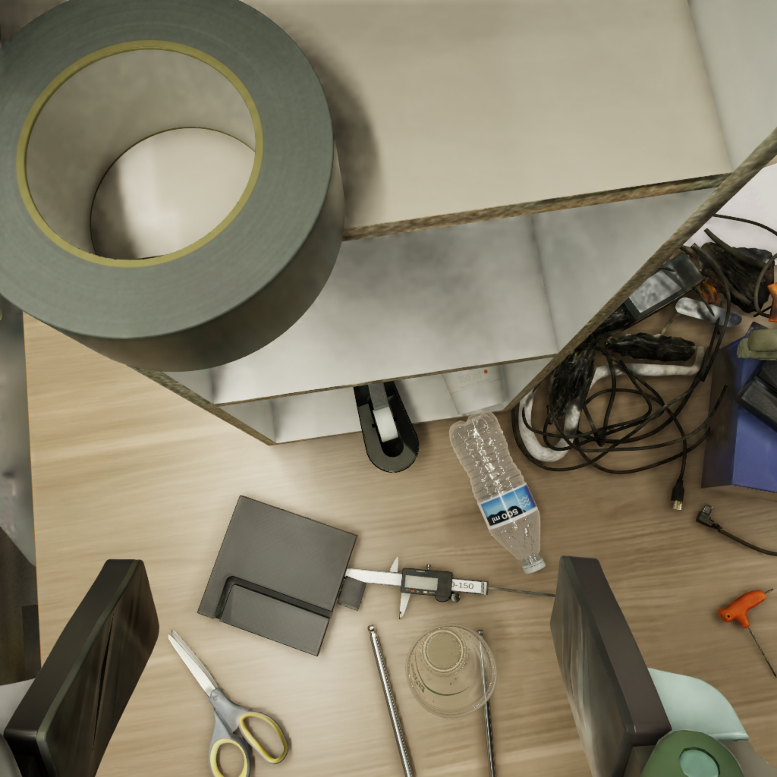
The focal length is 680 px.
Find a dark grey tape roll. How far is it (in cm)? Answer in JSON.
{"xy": [165, 309], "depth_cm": 21.1}
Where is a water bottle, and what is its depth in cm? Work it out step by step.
Pixel: (507, 512)
Endpoints: (467, 418), (532, 562)
Apparent span = √((532 − 467)² + (562 − 418)²) = 158 px
Physical span ≈ 18.6 cm
Depth = focal length × physical span ÷ apparent span = 680 × 18.6 ÷ 158 = 80.1 cm
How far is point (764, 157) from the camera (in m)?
0.261
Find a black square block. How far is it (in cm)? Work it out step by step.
Pixel: (290, 567)
Endpoints: (218, 552), (360, 603)
Apparent span = √((360 − 218)² + (603 − 552)²) = 151 px
Physical span ≈ 18.3 cm
Depth = focal length × physical span ÷ apparent span = 680 × 18.3 ÷ 151 = 82.4 cm
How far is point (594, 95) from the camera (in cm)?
27.7
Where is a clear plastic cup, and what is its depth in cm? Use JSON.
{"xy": [441, 684], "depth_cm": 78.1}
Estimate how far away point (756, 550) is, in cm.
83.4
